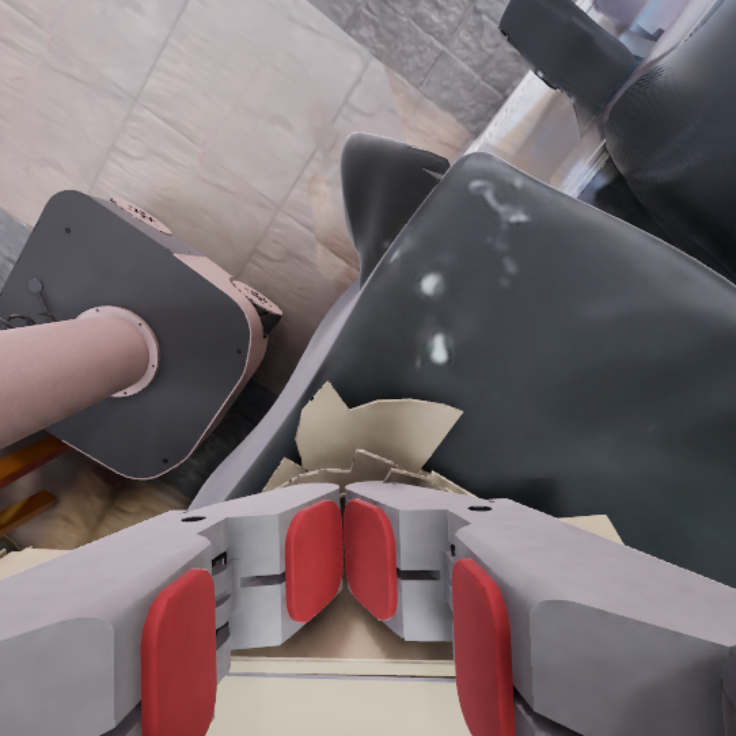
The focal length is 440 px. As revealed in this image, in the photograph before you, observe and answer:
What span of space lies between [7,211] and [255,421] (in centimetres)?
79.8

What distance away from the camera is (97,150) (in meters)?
1.072

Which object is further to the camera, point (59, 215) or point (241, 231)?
point (241, 231)

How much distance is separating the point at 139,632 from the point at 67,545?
156.8cm

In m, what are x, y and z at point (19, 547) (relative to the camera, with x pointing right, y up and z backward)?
(-1.038, -0.538, -1.283)

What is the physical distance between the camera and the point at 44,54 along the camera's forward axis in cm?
103.2

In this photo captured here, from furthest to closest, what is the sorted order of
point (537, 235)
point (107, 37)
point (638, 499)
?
point (107, 37) > point (638, 499) > point (537, 235)

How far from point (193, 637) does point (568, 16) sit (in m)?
0.515

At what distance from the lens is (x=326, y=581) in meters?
0.132

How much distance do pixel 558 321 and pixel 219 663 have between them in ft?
0.543

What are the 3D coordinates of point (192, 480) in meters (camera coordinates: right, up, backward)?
(-0.503, -0.322, -1.245)

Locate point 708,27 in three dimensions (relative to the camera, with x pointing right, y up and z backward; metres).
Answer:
(0.204, 0.204, -0.279)

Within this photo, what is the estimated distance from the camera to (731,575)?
20.9 centimetres

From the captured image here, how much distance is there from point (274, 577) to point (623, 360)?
0.521ft

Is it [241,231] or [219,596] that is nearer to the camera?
[219,596]

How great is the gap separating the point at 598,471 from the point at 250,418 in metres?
1.103

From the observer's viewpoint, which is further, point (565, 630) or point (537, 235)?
point (537, 235)

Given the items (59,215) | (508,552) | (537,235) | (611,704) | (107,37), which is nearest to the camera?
(611,704)

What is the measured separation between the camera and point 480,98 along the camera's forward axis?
106.2cm

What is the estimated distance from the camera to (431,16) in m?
1.028

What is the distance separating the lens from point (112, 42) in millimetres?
1029

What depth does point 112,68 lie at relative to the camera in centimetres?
103.9

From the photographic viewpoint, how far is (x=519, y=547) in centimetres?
8.0
